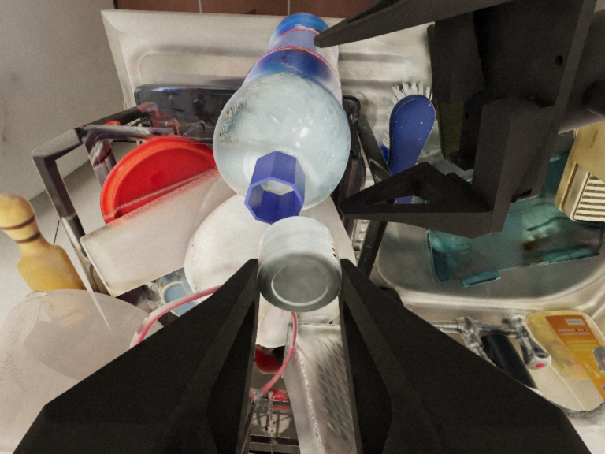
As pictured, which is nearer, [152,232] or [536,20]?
[536,20]

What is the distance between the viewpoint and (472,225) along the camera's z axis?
18.0cm

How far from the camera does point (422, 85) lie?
37.6 centimetres

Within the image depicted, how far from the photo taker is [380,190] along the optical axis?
0.672 feet

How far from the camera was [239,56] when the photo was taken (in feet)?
1.218

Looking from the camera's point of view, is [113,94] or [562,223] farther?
[113,94]

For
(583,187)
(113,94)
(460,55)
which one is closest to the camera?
(460,55)

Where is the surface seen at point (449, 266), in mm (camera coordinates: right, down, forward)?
(276, 76, 612)

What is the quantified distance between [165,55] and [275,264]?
376 millimetres

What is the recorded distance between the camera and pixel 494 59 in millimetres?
174

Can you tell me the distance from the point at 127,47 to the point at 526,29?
0.391m

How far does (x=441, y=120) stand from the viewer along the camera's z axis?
1.288 feet

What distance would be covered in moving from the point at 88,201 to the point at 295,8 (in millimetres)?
927

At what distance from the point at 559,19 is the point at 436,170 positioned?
0.314 feet

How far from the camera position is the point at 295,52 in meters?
0.191

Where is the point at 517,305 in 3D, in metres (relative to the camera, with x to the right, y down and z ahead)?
(0.400, 0.146, 0.608)

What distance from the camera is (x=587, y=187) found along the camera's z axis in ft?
1.323
